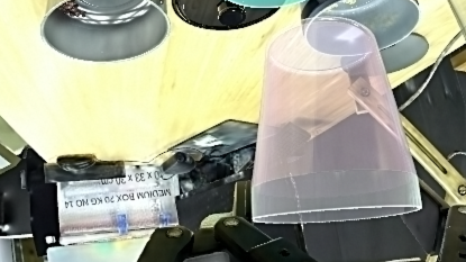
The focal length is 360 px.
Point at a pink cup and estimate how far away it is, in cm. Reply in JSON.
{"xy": [339, 109], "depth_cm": 12.7}
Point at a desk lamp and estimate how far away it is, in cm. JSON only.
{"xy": [459, 189], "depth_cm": 45.7}
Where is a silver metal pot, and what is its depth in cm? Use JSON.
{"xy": [117, 29], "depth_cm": 34.7}
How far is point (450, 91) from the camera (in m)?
1.771
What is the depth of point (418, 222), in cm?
14.5
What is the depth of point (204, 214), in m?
0.932
